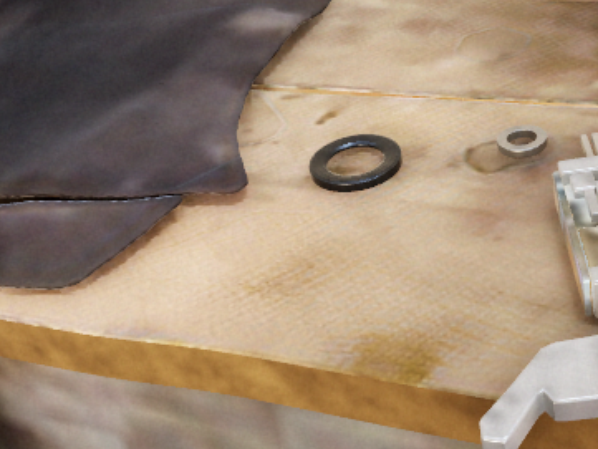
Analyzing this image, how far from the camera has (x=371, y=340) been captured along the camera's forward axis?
0.927ft

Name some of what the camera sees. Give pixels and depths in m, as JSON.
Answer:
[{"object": "dark brown sheet", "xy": [67, 43], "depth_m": 0.461}, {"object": "black seal ring", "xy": [390, 168], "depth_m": 0.343}, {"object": "small grey ring", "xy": [504, 138], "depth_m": 0.344}]

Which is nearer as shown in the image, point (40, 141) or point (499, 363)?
point (499, 363)

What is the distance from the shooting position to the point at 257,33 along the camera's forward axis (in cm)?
43.6

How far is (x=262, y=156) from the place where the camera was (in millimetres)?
372

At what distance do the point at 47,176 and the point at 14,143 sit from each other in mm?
37

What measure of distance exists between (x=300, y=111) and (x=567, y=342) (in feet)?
0.541

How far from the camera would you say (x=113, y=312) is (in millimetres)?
315

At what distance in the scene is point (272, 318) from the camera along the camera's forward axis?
0.978ft

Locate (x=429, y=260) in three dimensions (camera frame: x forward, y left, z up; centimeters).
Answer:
(30.6, -3.7, -1.0)

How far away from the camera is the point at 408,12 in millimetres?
445

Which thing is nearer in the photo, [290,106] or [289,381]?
[289,381]

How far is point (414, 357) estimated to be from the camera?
0.900ft

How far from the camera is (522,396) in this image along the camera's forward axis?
24.6 centimetres

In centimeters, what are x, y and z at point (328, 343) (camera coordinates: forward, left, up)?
(28.5, -0.8, -3.1)

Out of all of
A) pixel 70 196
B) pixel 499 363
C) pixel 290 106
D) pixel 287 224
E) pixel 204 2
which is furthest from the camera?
pixel 204 2

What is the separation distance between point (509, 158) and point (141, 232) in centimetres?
11.8

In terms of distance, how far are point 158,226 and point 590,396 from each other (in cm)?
15.8
